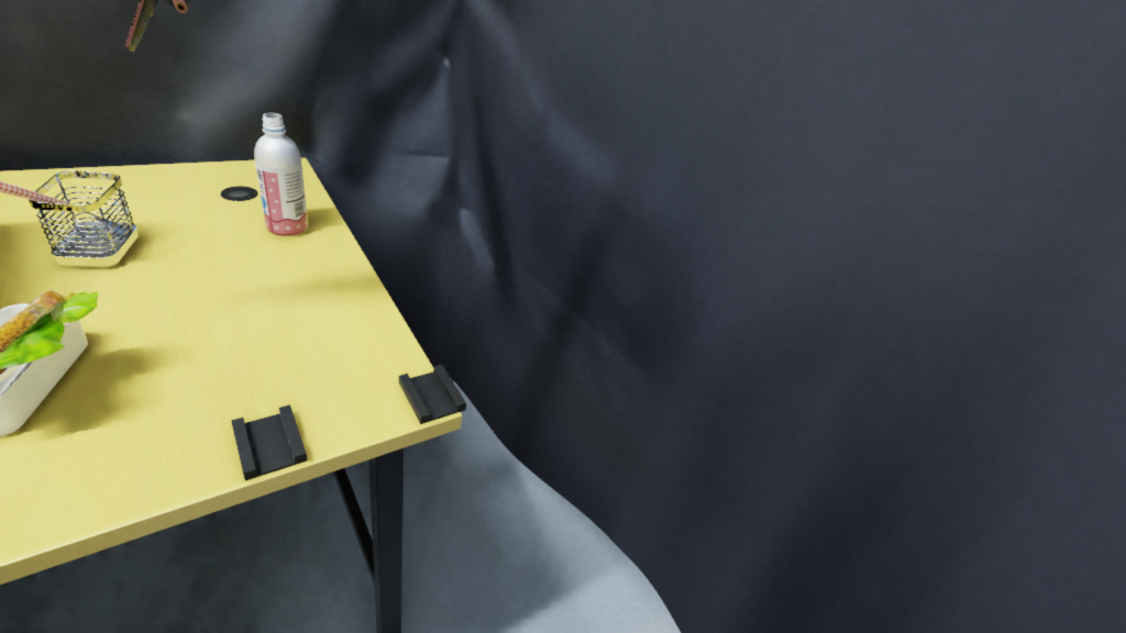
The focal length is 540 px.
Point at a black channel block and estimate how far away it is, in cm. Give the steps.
Pixel: (428, 389)
Edge pixels: (410, 404), (453, 382)
Size in pixels = sqrt((453 - 410)**2 + (404 - 382)**2) = 48 px
True size ~ 6.0 cm
Depth = focal length * true size / size in pixels = 540 * 6.0 / 48 = 67.5 cm
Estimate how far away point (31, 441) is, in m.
0.538
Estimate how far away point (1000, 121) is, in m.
0.497
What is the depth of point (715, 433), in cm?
88.0
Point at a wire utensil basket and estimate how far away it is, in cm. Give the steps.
Pixel: (103, 244)
Edge pixels: (68, 170), (99, 266)
Size in pixels = sqrt((99 - 68)**2 + (266 - 170)**2) = 101 px
True size ~ 14.6 cm
Depth = focal length * true size / size in pixels = 540 * 14.6 / 101 = 78.1 cm
